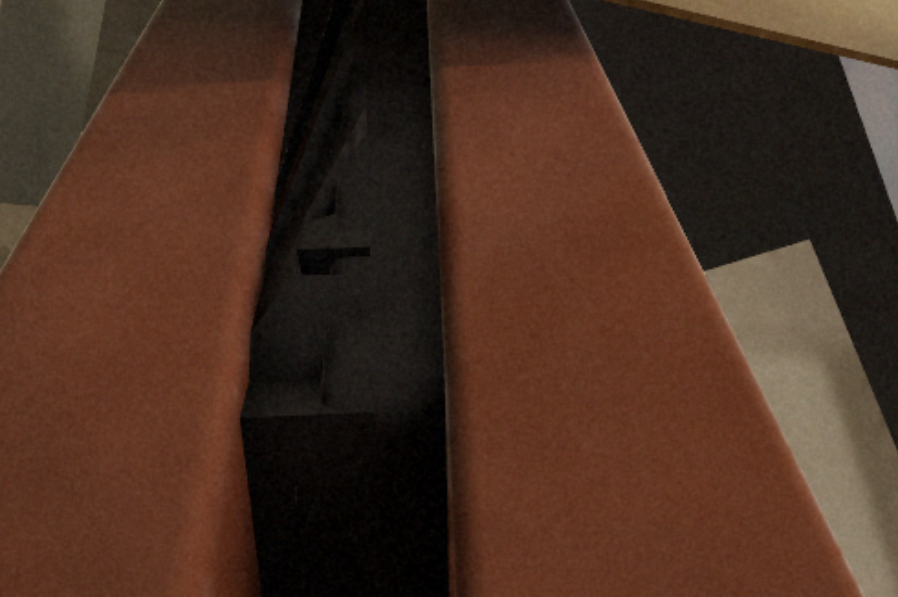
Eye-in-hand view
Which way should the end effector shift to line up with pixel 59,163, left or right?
left

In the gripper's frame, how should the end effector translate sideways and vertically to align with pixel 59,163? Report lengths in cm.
5 centimetres left, 6 centimetres down

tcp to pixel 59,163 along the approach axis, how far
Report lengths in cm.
about 12 centimetres

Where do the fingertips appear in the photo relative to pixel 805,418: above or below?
above

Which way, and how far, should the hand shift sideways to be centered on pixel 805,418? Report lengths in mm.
56 millimetres right

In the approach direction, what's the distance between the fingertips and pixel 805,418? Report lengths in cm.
about 9 centimetres

